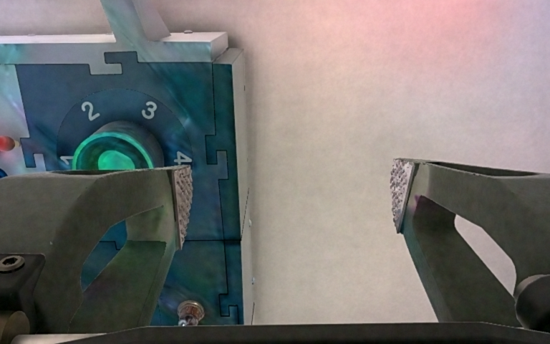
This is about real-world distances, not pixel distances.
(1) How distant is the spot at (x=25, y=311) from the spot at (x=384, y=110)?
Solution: 281 mm
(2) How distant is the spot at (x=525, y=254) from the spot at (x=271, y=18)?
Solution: 249 mm
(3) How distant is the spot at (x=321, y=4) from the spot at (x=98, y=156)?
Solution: 169 mm
